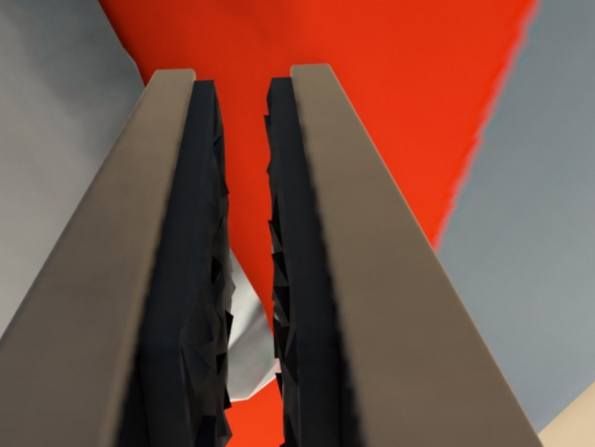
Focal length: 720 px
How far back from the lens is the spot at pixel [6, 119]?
9.4 centimeters.
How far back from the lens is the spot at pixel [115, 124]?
9.8 centimeters.
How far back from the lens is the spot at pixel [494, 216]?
12.6 centimeters.
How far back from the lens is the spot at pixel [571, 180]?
12.0 centimeters.
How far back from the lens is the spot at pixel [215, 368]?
5.0 centimeters.
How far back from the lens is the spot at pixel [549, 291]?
13.6 centimeters.
